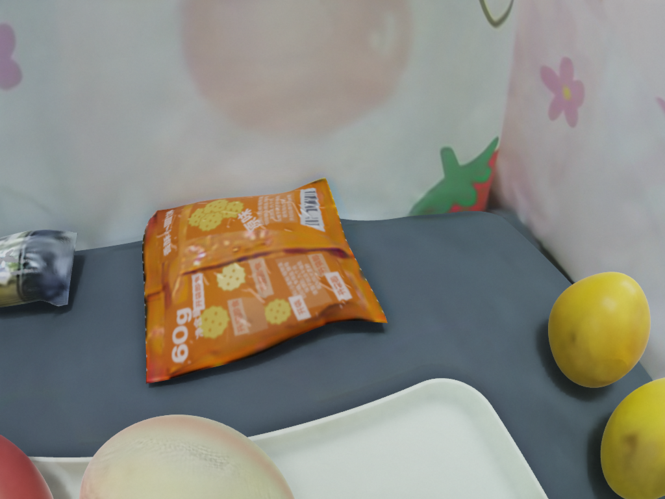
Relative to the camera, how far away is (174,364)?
150mm

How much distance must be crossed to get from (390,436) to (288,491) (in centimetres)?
7.4

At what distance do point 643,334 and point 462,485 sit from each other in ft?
0.51

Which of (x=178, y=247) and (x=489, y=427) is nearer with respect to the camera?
(x=489, y=427)

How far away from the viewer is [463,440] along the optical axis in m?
0.14

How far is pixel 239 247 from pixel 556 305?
219mm

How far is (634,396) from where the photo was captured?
115 millimetres

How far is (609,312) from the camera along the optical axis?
5.57 inches

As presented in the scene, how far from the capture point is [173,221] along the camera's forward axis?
211mm

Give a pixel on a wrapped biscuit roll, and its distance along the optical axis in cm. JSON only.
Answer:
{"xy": [26, 274], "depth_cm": 14.1}

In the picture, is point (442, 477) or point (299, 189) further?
point (299, 189)

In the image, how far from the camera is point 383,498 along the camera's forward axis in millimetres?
116

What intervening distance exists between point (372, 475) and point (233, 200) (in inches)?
7.93

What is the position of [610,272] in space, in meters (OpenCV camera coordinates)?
(0.196, 0.016, 0.163)

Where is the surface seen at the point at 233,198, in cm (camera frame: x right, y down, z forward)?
(-7.6, -3.9, 23.4)

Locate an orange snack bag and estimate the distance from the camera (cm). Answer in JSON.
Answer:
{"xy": [217, 314], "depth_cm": 16.5}

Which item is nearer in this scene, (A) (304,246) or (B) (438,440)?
(B) (438,440)

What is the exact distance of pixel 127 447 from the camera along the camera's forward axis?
0.218 feet

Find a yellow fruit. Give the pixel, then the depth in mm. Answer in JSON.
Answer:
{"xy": [589, 352], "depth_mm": 146}

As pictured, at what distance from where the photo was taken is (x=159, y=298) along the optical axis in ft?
0.58
